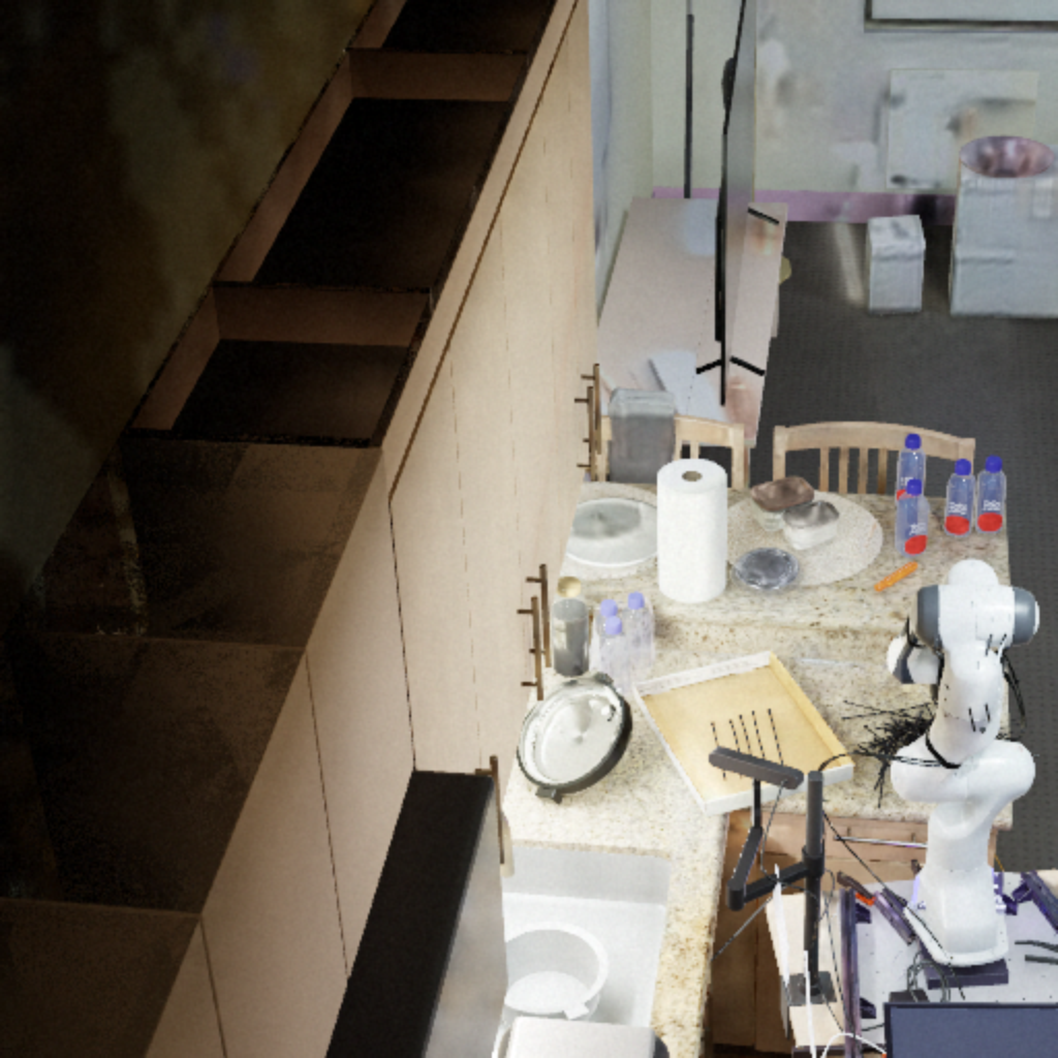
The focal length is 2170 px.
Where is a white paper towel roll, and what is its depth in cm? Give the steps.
Pixel: (685, 558)
Edge pixels: (692, 458), (692, 602)
Size in the image = 602 − 458 = 144 px
Real size ≈ 31.6 cm
Distance = focal length × real size ÷ size in the image = 2170 × 31.6 ÷ 144 = 476.2 cm
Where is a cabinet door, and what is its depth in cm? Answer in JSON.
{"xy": [542, 575], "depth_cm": 359.7}
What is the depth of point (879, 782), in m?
4.377
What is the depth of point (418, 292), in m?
2.831
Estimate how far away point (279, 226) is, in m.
3.163
